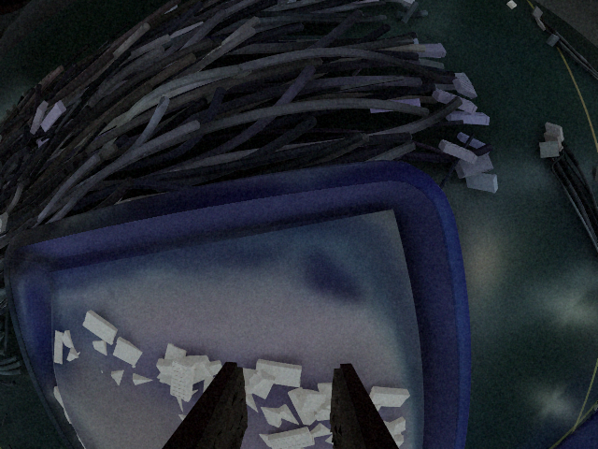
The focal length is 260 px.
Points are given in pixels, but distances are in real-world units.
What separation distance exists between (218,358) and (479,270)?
0.17m

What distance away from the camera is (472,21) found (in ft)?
0.51

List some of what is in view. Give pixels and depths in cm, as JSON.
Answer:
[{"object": "white connector housing", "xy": [187, 374], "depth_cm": 9.0}]

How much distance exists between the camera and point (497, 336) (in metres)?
0.14

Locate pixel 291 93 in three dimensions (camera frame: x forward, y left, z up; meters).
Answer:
(0.109, 0.003, 0.061)

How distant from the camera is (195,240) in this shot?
135 mm

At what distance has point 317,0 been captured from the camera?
13.3 centimetres

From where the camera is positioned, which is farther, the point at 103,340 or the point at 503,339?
the point at 503,339

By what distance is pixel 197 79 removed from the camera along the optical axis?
3.84 inches

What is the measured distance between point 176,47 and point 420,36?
0.581ft

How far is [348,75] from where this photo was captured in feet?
0.48

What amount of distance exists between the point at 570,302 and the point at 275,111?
1.006ft

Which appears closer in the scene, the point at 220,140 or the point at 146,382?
the point at 146,382

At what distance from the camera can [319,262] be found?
0.12 meters

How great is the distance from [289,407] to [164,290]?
81 millimetres

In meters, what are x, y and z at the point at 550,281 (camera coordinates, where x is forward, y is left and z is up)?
(0.144, -0.217, -0.049)

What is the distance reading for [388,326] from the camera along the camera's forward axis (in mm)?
111
